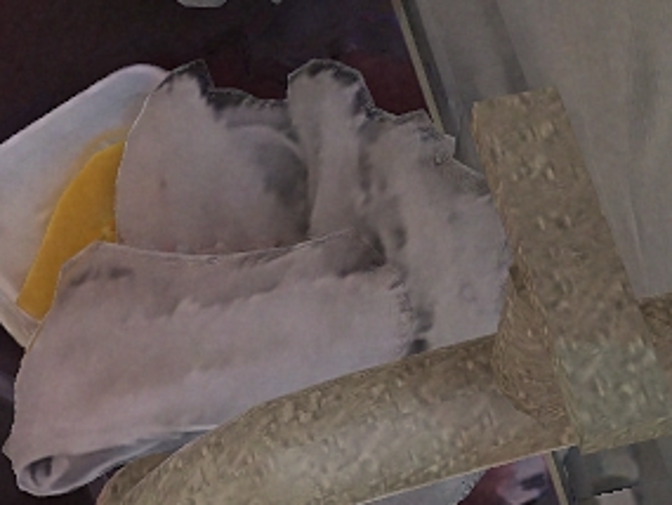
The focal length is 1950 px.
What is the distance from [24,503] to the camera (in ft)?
2.175

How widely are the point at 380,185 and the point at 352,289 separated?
0.151ft

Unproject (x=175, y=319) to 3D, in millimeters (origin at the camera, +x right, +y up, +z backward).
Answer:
(-51, -21, -614)

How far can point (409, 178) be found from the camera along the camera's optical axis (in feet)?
2.134

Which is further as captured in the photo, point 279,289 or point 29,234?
point 29,234

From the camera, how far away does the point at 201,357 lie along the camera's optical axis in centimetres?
60.3

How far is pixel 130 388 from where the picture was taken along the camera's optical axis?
60.2cm

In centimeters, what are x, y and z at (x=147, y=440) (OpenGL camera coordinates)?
(-5.8, -5.7, -59.5)

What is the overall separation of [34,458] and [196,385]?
5.6 centimetres

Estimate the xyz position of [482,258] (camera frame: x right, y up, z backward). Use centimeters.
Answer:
(4.7, -0.2, -63.4)

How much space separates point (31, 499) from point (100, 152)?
129 mm

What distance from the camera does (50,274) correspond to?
0.671 metres

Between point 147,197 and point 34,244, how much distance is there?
1.86 inches

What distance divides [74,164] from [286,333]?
140 mm

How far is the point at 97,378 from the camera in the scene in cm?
60.8

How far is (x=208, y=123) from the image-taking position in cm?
68.6

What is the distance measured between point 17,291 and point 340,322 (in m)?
0.133

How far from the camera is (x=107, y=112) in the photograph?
28.34 inches

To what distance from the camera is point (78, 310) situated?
2.084 ft

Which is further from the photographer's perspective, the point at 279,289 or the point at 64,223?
the point at 64,223

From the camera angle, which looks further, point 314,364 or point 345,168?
point 345,168
